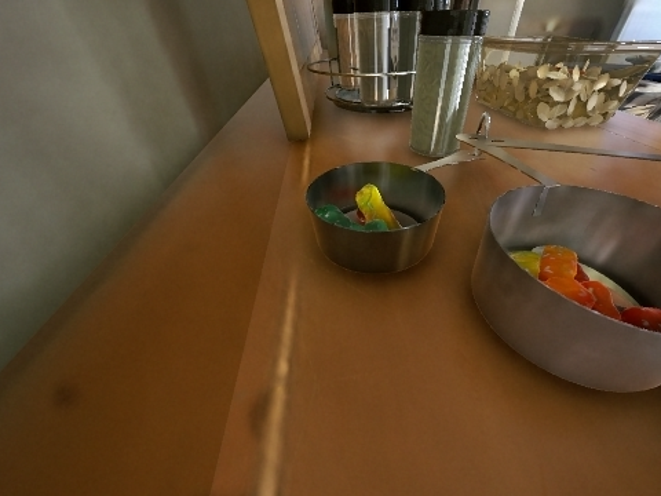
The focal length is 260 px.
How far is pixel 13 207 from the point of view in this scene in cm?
14.4

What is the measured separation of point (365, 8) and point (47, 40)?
223 millimetres

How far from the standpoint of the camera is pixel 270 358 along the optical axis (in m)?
0.092

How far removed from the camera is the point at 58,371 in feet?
0.330

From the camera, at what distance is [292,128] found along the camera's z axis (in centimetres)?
24.5

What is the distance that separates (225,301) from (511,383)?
108 mm

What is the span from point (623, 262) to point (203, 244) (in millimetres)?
193

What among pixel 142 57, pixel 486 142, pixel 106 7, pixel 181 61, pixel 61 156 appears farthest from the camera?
pixel 181 61

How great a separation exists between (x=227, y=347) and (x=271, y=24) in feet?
0.726

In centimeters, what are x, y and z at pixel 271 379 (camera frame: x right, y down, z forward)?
(-1.7, 4.2, 8.7)

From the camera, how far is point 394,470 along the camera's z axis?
0.209ft

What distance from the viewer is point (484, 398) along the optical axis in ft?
0.233

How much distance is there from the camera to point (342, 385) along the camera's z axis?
81mm

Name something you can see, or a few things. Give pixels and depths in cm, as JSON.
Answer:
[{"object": "spice jar", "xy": [438, 117], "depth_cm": 18.3}, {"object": "small steel measuring cup", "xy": [422, 215], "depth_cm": 13.8}, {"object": "orange jelly sweet", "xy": [559, 265], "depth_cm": 8.4}, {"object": "clear lunch box", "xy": [503, 87], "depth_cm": 27.2}]

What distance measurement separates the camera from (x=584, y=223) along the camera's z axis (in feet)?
0.316

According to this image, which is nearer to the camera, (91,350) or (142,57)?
(91,350)

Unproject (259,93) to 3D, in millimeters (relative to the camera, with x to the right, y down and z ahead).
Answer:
(-102, -244, 436)
